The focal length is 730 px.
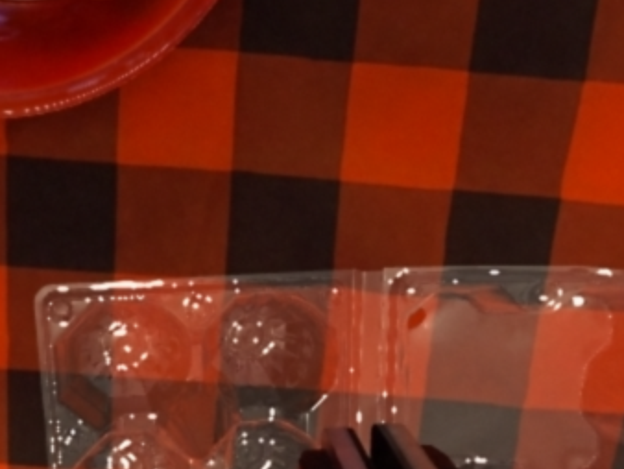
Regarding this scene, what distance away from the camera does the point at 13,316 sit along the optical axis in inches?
10.29

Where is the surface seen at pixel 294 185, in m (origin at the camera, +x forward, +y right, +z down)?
(0.272, -0.008, -0.017)

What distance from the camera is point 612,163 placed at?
0.950 feet

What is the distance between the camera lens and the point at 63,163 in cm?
25.8

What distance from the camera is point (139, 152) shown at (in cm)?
26.2

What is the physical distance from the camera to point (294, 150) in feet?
0.887

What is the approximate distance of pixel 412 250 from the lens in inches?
11.11

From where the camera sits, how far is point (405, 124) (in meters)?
0.276

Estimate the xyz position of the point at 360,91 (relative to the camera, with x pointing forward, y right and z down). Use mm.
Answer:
(272, 15, -49)

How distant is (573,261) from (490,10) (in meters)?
0.096

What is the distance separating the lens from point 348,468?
0.456ft

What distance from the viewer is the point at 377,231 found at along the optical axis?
0.916 feet

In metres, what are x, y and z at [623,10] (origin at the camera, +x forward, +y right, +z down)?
(0.282, 0.103, -0.074)
